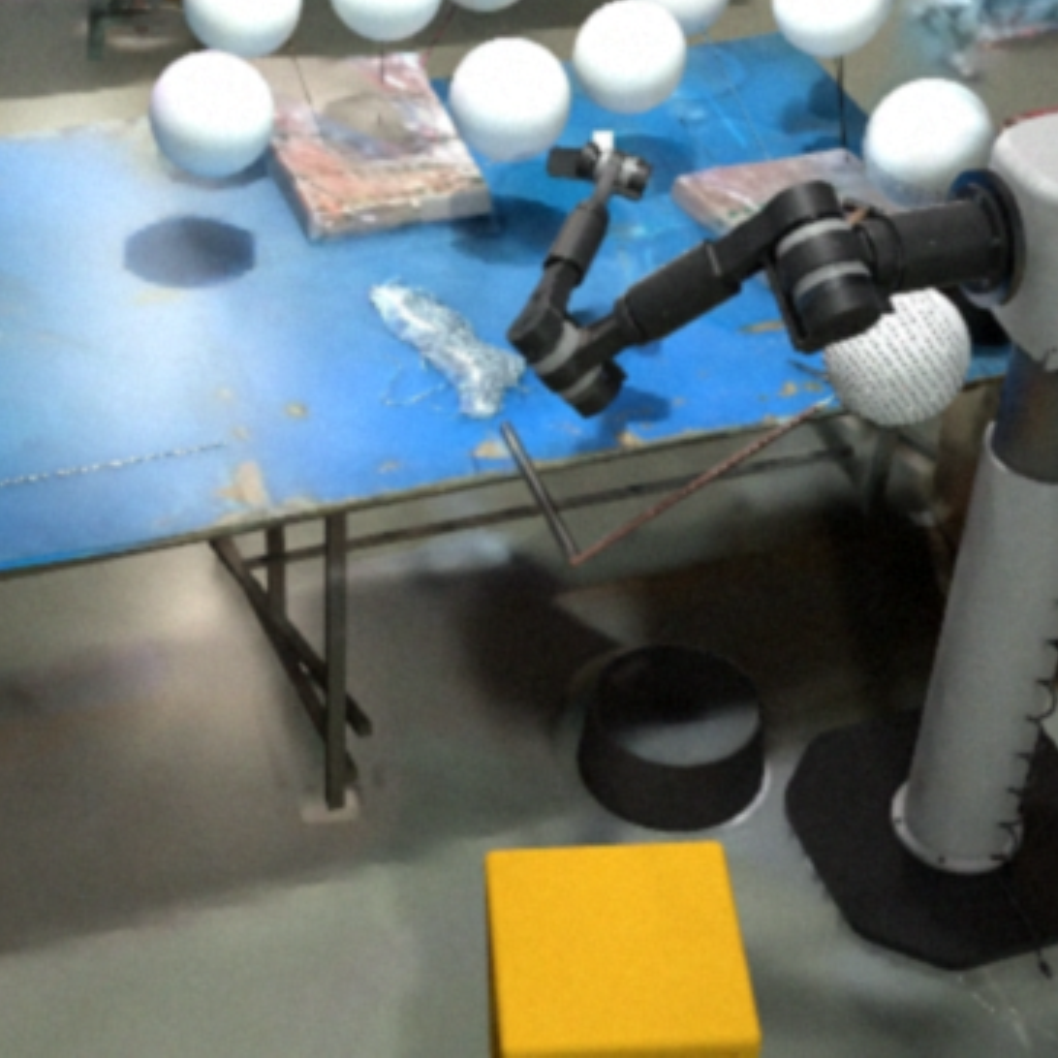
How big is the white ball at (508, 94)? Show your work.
True size ≈ 19.6 cm
Endpoints: (508, 38), (508, 162)
Size in pixels = 162 - 38 = 124 px
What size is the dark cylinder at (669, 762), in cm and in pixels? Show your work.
True size ≈ 33.5 cm
Endpoints: (669, 643), (669, 830)
Size in pixels = 830 - 643 = 187 px
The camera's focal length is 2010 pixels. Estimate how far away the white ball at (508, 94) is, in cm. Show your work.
Depth = focal length * true size / size in pixels = 2010 * 19.6 / 124 = 317.7 cm
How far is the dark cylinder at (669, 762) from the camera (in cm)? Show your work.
Depth = focal length * true size / size in pixels = 2010 * 33.5 / 187 = 360.1 cm
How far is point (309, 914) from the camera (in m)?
3.186
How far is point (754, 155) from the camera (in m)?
3.735
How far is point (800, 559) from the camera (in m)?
3.888
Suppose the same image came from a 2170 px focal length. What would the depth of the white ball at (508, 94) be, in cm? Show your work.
Depth = focal length * true size / size in pixels = 2170 * 19.6 / 124 = 343.0 cm
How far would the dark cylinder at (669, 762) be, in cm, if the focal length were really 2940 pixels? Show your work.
Depth = focal length * true size / size in pixels = 2940 * 33.5 / 187 = 526.7 cm
